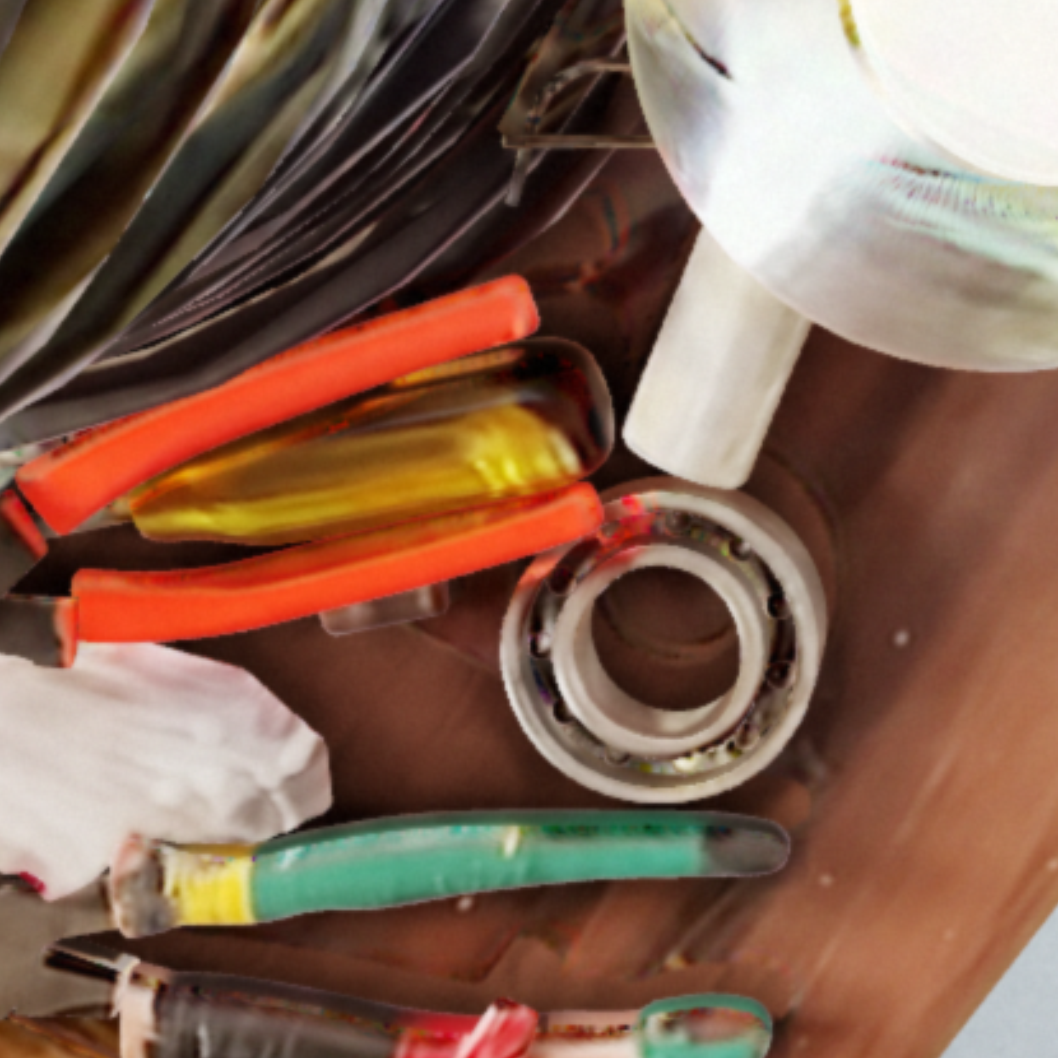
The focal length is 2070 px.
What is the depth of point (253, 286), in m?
0.345
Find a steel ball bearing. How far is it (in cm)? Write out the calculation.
Position in the image: (781, 666)
Edges: (550, 759), (787, 522)
Size in pixels = sqrt((787 - 550)^2 + (759 - 522)^2) = 335 px
True size: about 6.0 cm
Distance from the camera = focal length * true size / size in pixels = 2070 * 6.0 / 335 = 37.1 cm
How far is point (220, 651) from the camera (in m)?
0.388
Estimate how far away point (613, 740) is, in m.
0.372
